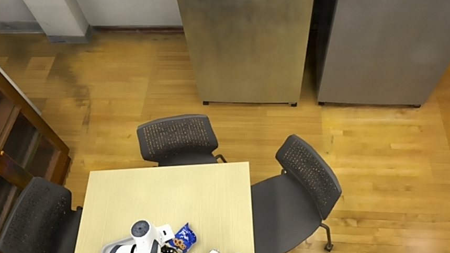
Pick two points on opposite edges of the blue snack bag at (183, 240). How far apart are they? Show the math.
Actual span: about 12.4 cm
Edge pixels: (175, 248), (193, 231)
Apparent span = sqrt((193 - 175)^2 + (248 - 231)^2) = 25 px
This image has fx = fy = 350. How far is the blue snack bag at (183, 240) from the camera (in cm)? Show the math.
Depth = focal length * actual span / apparent span = 350 * 12.4 / 25 = 173.6 cm
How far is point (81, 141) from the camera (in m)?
3.000
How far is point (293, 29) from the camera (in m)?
2.272
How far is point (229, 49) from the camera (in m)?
2.461
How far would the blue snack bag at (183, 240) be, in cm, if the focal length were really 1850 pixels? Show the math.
Depth = focal length * actual span / apparent span = 1850 * 12.4 / 25 = 917.6 cm
